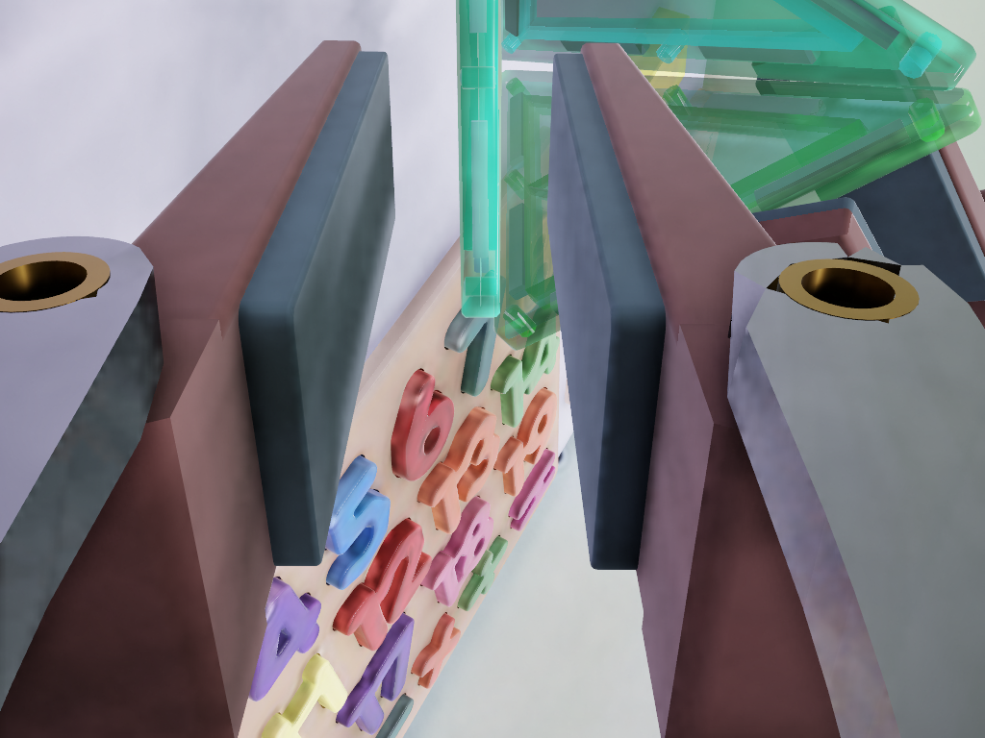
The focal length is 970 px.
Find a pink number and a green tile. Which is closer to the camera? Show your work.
Pink number: pixel (468, 554), depth ≈ 39.3 cm
Green tile: pixel (484, 173), depth ≈ 14.4 cm
Comparison: 14.4 < 39.3
Closer: green tile
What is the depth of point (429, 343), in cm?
28.1
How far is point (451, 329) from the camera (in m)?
0.289
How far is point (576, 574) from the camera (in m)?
0.495
